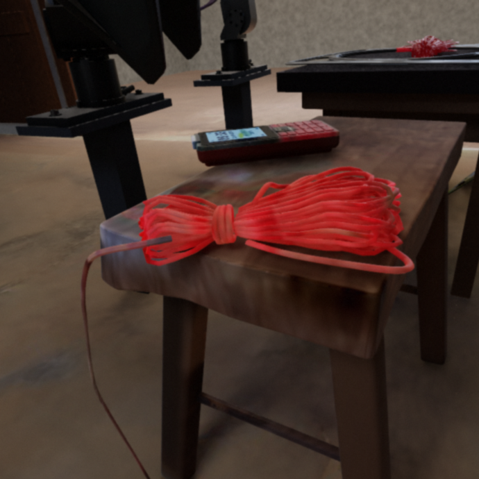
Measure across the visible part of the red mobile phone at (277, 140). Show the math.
Actual size ≈ 11.9 cm
Endpoints: (196, 150), (339, 134)
Apparent size = sqrt((339 - 196)^2 + (150 - 134)^2) = 144 px
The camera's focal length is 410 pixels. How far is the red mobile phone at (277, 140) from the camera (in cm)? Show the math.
Distance = focal length * actual size / apparent size = 410 * 11.9 / 144 = 33.9 cm
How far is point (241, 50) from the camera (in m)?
0.925
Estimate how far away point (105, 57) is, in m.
0.566
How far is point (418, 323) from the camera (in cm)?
61.8
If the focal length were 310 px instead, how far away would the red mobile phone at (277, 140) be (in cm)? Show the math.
Distance = focal length * actual size / apparent size = 310 * 11.9 / 144 = 25.6 cm
